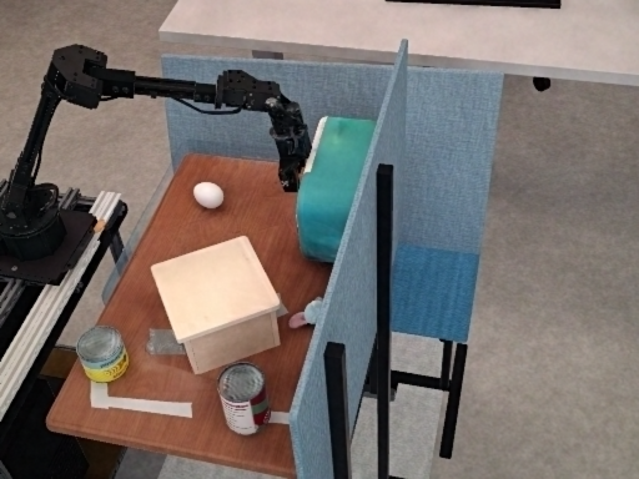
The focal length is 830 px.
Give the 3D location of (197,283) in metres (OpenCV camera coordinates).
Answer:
(-0.173, 0.063, 1.184)

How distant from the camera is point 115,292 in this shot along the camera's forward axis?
131.5cm

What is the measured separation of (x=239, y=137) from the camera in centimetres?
157.3

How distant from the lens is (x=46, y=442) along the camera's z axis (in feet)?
4.808

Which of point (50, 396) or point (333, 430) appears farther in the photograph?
point (50, 396)

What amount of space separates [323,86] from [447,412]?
814 millimetres

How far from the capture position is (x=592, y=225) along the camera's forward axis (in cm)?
226.9

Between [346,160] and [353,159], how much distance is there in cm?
1.2

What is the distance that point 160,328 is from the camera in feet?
4.134

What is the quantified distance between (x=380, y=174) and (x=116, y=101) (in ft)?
6.079

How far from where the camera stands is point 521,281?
2146 mm

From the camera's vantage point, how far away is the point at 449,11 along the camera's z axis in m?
1.718

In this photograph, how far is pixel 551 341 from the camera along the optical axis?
2.011 metres

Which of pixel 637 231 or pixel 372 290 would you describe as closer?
pixel 372 290

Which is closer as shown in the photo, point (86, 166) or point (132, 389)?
point (132, 389)

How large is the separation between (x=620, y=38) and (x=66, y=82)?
1.065 meters

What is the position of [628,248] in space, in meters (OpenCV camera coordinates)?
(0.817, 0.025, 2.203)

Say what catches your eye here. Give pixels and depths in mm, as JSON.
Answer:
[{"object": "white egg", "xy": [211, 198], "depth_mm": 1405}, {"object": "can", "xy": [102, 356], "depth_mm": 1167}, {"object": "wooden drawer box", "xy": [197, 293], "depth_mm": 1171}]
